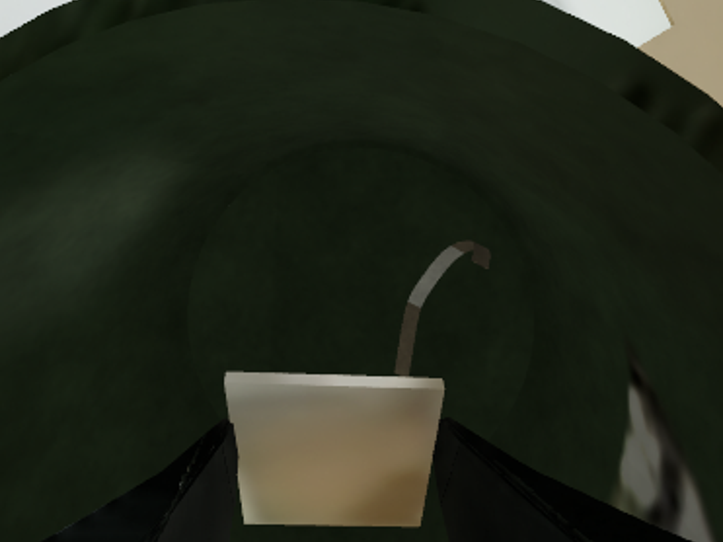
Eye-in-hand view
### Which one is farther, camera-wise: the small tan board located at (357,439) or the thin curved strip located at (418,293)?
The thin curved strip

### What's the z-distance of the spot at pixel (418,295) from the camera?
270 millimeters

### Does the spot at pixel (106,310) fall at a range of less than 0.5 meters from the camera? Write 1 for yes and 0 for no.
1

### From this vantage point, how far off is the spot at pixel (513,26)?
103 millimeters

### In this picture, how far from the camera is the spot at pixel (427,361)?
275 millimeters

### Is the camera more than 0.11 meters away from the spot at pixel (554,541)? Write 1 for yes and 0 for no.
0

